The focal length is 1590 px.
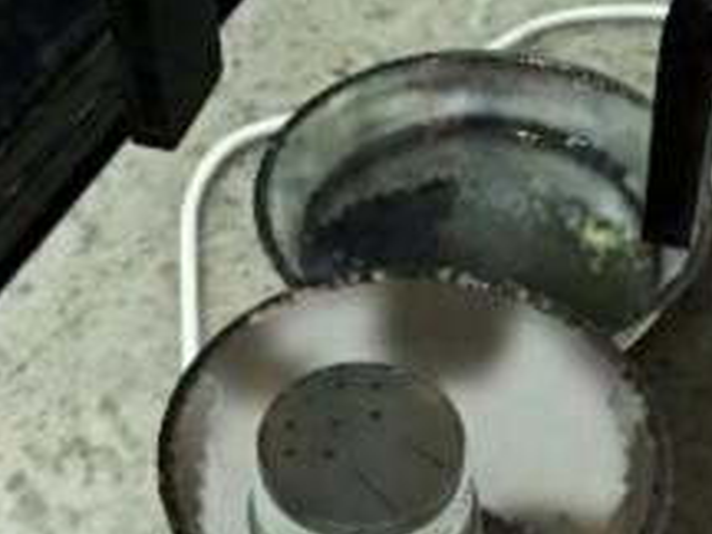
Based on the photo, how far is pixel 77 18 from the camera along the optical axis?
0.51 m

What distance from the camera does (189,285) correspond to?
1.545 ft

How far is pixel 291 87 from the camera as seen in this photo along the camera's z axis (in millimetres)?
546

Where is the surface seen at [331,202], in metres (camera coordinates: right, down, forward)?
(-0.008, -0.020, 0.502)

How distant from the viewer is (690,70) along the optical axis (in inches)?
7.73

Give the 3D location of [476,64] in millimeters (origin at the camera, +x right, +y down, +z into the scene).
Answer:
(39, -66, 513)

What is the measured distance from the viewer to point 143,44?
0.22 m

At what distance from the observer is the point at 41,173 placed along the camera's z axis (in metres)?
0.49

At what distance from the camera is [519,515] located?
40.8cm

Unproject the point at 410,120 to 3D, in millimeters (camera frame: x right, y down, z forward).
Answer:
(18, -48, 520)

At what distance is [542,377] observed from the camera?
37.2 cm

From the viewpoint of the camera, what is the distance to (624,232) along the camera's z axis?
0.49m
